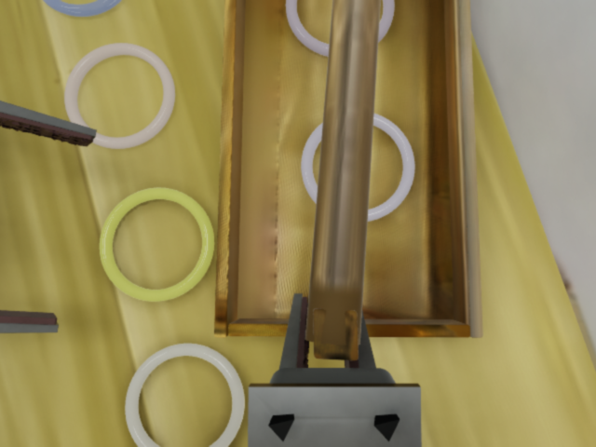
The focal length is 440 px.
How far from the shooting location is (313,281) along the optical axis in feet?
0.459

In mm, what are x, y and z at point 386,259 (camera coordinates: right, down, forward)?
(56, 23, 278)

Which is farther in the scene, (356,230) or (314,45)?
(314,45)

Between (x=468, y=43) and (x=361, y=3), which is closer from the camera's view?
(x=361, y=3)

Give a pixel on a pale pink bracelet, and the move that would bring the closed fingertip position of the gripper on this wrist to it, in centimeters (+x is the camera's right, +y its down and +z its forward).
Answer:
(165, 73), offset (-9.9, -13.8, 10.8)

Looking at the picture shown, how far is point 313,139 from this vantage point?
28.1 cm

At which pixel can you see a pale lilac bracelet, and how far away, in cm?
(372, 212), 27.3 cm

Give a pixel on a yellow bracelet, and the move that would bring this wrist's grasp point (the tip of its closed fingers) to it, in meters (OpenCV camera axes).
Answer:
(108, 248), offset (-0.131, -0.024, 0.098)

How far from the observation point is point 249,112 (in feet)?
0.964

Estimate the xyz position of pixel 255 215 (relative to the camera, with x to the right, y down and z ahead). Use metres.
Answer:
(-0.027, -0.005, 0.285)

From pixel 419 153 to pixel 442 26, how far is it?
0.089 meters

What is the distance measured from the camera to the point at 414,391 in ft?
0.225

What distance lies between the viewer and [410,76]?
291 mm

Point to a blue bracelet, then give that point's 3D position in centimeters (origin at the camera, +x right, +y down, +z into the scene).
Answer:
[81,11], at (-14.5, -14.2, 30.6)

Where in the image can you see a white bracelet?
[210, 354]

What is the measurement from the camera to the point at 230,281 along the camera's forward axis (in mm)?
257

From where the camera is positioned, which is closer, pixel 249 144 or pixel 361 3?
pixel 361 3

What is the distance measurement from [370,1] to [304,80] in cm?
14.4

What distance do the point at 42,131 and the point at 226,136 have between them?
0.299ft

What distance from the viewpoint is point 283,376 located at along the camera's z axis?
3.18 inches

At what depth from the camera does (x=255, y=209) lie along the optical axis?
0.938 feet

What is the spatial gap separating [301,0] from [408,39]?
3.05 inches
